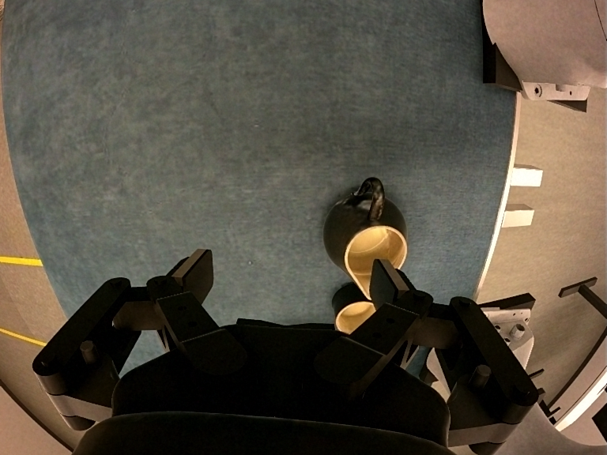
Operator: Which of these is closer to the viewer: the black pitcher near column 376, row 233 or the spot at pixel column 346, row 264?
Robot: The spot at pixel column 346, row 264
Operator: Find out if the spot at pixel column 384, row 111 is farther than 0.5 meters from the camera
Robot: No
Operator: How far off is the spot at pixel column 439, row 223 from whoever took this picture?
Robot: 0.325 meters
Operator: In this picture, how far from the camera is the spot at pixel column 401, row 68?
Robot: 0.247 meters
